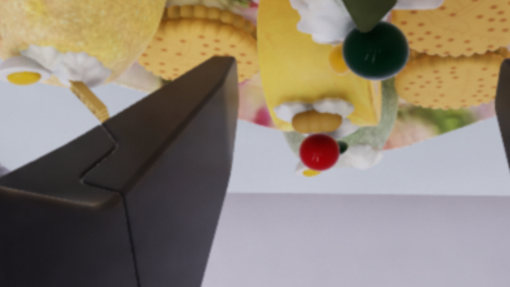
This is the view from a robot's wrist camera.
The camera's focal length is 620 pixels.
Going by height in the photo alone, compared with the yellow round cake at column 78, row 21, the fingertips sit lower.
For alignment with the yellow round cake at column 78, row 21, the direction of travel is left.
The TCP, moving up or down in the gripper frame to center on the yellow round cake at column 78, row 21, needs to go 15 millimetres down.
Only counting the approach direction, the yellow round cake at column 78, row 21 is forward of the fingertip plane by 63 millimetres.
